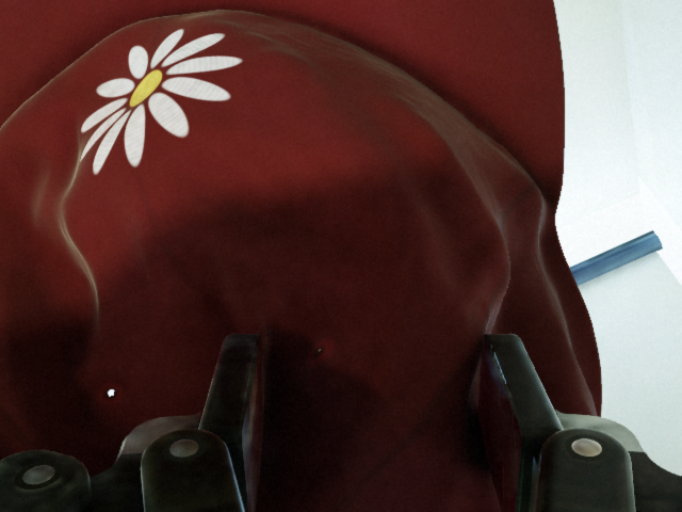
**Question:** Compared with pixel (493, 386), is pixel (313, 83) farther from the camera? True or false?
**Answer:** True

**Question:** Depth of pixel (407, 58) from the viewer? In cm, please.
**Answer:** The range from the camera to pixel (407, 58) is 20.9 centimeters.

**Question:** What is the depth value of pixel (92, 66)? In cm, please.
**Answer:** Measured from the camera, pixel (92, 66) is 20.8 centimeters away.

**Question:** If I'm looking through this camera, how far away is pixel (264, 475)? In cm, please.
**Answer:** The estimated depth of pixel (264, 475) from the camera is 14.9 centimeters.

**Question:** Now determine: pixel (69, 468) or pixel (165, 347), which is farther from the camera?
**Answer:** Looking at pixel (69, 468) and pixel (165, 347), the one further back is pixel (165, 347).

**Question:** How far apart are pixel (407, 58) and pixel (92, 66) in real space, point to point? In cm, please.
**Answer:** The real-world distance between pixel (407, 58) and pixel (92, 66) is approximately 8.0 centimeters.

